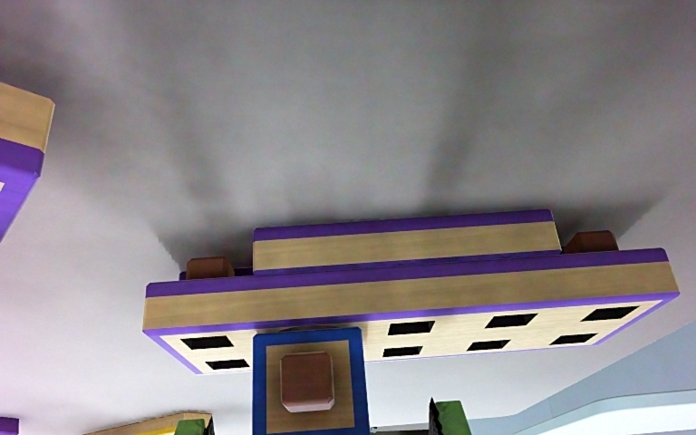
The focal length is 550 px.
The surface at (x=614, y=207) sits 18 cm from the camera.
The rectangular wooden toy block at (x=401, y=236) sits 17 cm from the camera.
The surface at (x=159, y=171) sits 14 cm from the camera.
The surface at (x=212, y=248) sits 19 cm from the camera.
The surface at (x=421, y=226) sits 17 cm from the camera.
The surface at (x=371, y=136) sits 14 cm from the camera.
